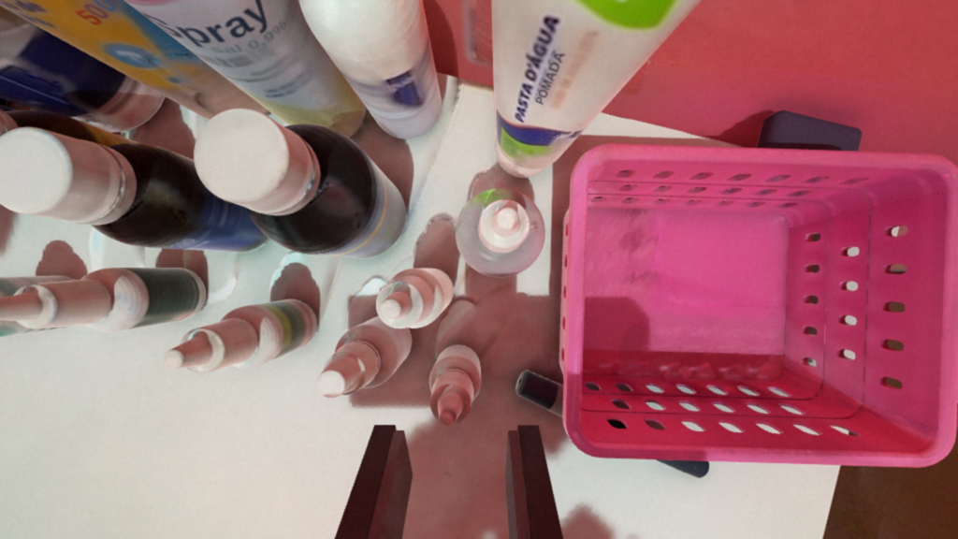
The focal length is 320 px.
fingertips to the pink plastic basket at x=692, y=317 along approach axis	8 centimeters.
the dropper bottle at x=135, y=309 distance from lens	15 centimeters.
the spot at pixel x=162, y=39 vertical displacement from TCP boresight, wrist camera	Up 12 centimeters.
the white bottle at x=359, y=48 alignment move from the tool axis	Left 3 centimeters, up 12 centimeters.
